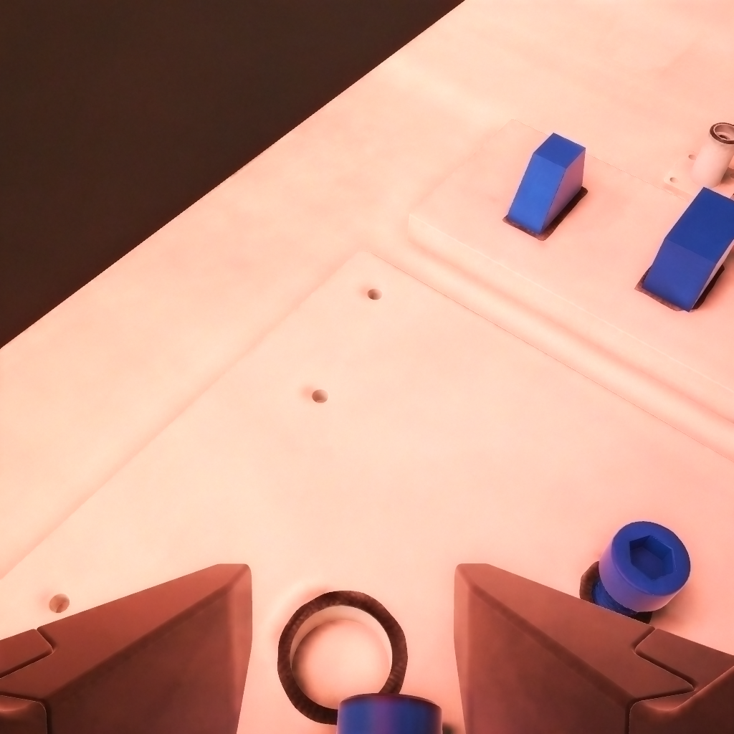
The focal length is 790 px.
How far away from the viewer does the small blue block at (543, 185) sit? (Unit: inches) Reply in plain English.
Looking through the camera, the small blue block at (543, 185) is about 7.3in away.
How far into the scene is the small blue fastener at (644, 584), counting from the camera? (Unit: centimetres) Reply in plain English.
In camera coordinates, the small blue fastener at (644, 584) has a depth of 12.3cm.
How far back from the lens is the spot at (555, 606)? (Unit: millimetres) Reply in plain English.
The spot at (555, 606) has a depth from the camera of 73mm.
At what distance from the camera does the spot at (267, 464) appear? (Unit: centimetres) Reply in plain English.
Along the camera's viewing axis, the spot at (267, 464) is 15.3cm out.
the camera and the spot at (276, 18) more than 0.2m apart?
yes
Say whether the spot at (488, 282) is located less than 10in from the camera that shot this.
yes
